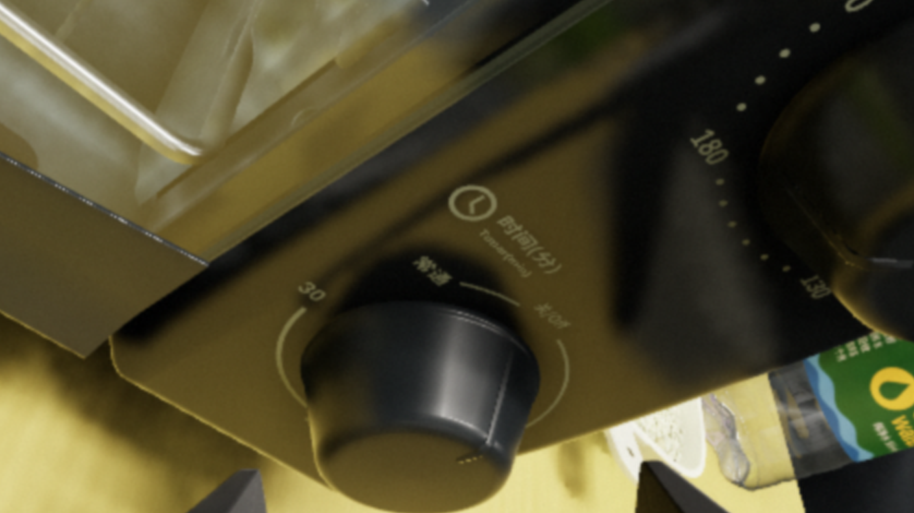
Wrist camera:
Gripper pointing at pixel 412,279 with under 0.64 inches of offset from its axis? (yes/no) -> no
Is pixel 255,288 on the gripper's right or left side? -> left
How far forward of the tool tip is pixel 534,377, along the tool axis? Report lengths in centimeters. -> 1.0 centimeters
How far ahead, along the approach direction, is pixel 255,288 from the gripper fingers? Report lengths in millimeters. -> 11 millimeters
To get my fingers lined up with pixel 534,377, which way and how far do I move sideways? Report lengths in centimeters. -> 1.3 centimeters to the right
